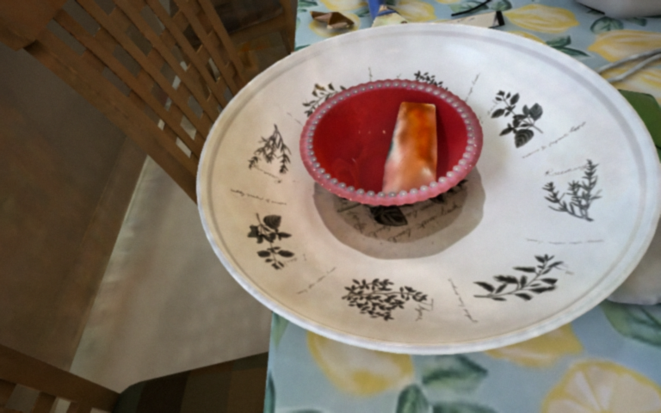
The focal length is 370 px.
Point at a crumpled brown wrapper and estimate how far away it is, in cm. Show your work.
Position in the image: (334, 20)
Edge pixels: (315, 19), (352, 21)
Apparent size = sqrt((352 - 315)^2 + (21 - 19)^2) = 37 px
Actual size: about 5.5 cm
Depth = focal length * actual size / apparent size = 370 * 5.5 / 37 = 55.0 cm
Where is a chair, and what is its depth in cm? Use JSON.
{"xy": [126, 111], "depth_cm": 45.2}
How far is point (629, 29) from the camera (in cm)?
43.8
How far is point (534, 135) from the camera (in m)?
0.321
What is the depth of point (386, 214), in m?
0.319
